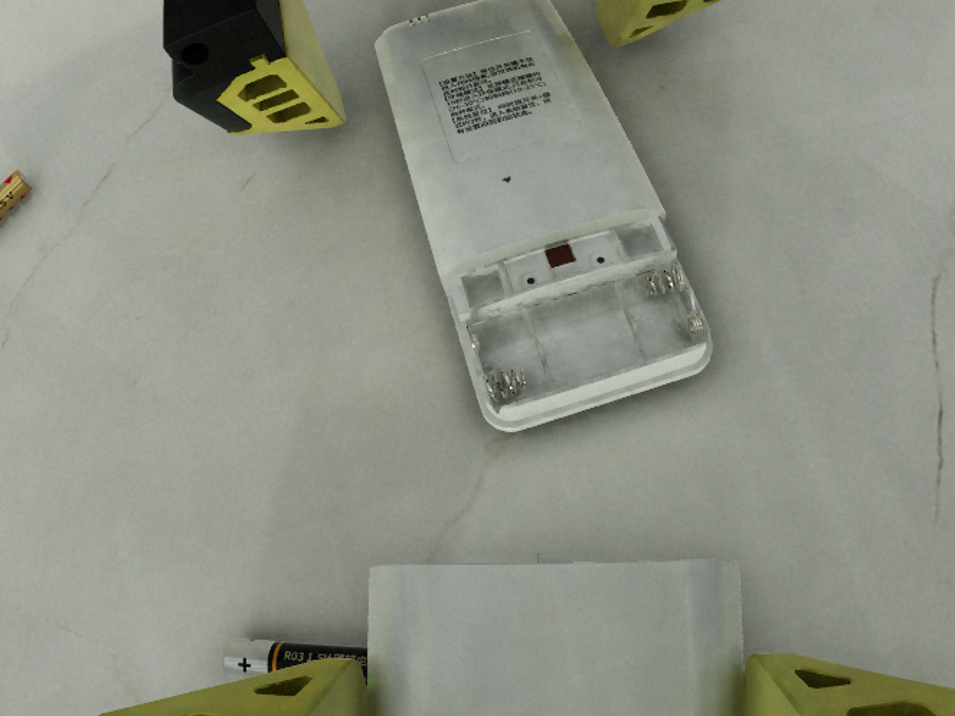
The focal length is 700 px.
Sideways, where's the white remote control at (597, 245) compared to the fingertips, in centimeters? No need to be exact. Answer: 1 centimetre right.
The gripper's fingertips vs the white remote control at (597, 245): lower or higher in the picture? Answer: The gripper's fingertips are lower in the picture.
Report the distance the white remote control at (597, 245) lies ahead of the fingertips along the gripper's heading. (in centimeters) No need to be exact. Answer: 8 centimetres more.
